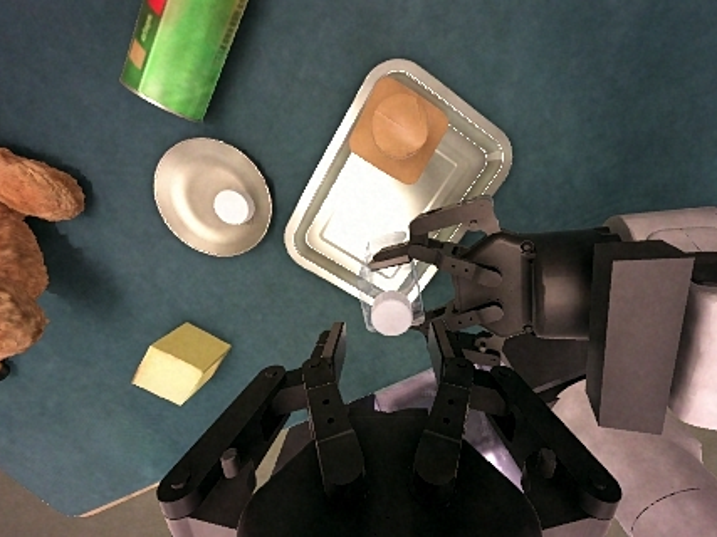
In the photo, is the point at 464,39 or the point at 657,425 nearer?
the point at 657,425

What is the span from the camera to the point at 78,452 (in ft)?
1.735

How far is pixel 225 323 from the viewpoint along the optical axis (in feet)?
1.365

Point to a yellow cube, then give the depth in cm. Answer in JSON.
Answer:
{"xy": [195, 354], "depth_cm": 38.4}

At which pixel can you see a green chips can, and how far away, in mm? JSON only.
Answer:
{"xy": [160, 44], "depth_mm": 254}

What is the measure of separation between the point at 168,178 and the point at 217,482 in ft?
1.145

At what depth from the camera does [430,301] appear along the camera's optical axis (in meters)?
0.373

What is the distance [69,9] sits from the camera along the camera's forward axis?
0.312 m

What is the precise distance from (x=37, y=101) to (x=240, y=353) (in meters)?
0.361

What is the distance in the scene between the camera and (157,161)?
1.156 feet

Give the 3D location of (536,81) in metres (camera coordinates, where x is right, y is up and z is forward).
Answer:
(0.189, 0.197, 0.280)

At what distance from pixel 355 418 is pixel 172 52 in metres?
0.320

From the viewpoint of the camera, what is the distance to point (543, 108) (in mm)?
286

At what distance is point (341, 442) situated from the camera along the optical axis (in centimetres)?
8.9

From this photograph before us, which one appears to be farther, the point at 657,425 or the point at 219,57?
the point at 219,57

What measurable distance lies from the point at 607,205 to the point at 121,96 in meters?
0.560

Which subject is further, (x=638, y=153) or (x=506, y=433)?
(x=638, y=153)

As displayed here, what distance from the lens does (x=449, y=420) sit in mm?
96

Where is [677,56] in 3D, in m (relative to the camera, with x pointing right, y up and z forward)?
(0.328, 0.217, 0.257)

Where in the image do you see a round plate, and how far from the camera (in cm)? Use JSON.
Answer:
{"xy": [183, 213], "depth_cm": 36.6}
